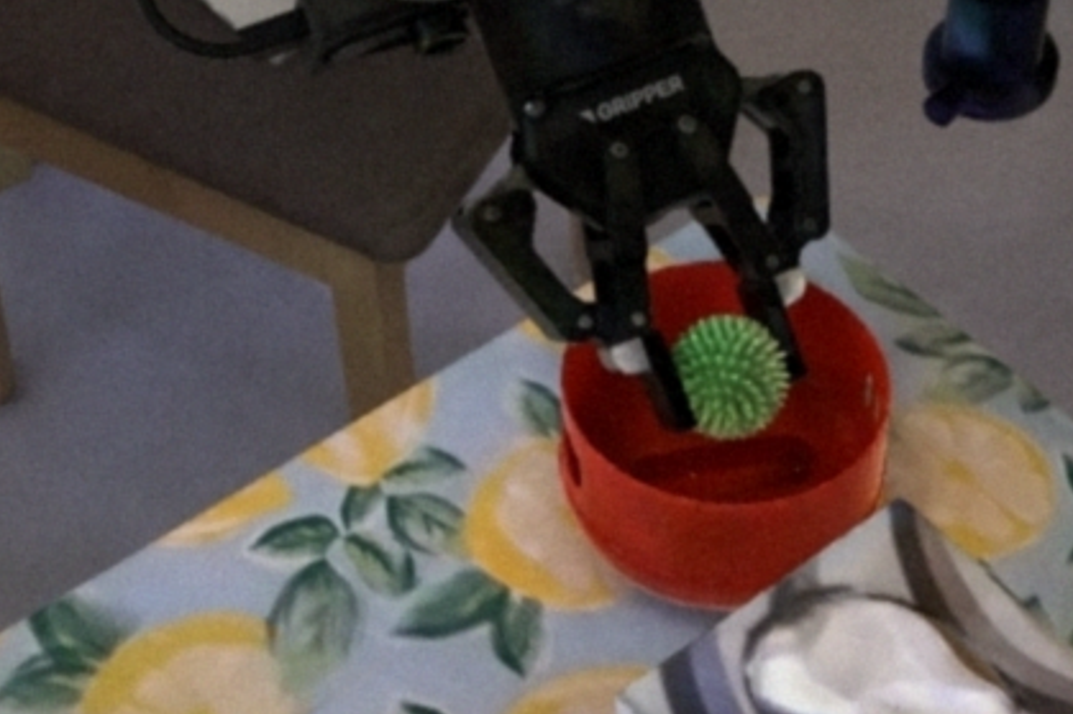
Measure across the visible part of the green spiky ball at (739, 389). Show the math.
Actual size ≈ 4.3 cm
Edge pixels: (717, 317), (753, 434)
Size in pixels = sqrt((753 - 717)^2 + (434 - 317)^2) = 122 px
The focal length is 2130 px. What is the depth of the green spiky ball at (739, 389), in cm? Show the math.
Depth = focal length * actual size / size in pixels = 2130 * 4.3 / 122 = 75.1 cm
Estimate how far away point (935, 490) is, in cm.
82.8
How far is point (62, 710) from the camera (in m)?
0.742
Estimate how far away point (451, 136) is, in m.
1.398
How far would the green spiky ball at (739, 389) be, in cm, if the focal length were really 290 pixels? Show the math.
Depth = focal length * actual size / size in pixels = 290 * 4.3 / 122 = 10.2 cm
